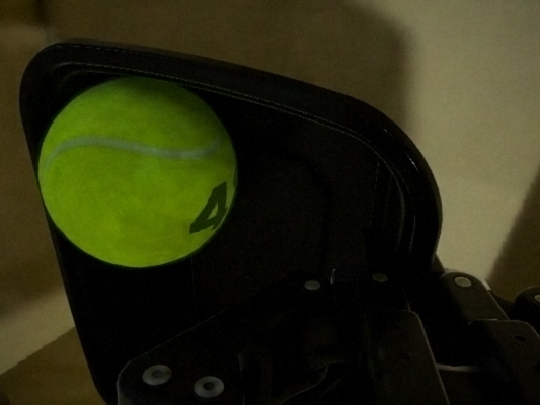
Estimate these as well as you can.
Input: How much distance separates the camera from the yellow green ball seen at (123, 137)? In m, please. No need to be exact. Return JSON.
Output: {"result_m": 0.14}
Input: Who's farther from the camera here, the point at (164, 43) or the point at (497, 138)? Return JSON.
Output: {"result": "point at (164, 43)"}
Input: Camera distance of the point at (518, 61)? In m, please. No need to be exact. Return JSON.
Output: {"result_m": 0.18}
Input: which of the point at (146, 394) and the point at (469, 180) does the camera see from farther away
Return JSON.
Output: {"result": "point at (469, 180)"}
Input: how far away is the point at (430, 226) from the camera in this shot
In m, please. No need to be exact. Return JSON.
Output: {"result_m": 0.12}
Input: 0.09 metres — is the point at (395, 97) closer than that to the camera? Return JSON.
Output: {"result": false}
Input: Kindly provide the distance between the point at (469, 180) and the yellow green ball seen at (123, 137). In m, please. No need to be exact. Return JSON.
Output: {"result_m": 0.15}
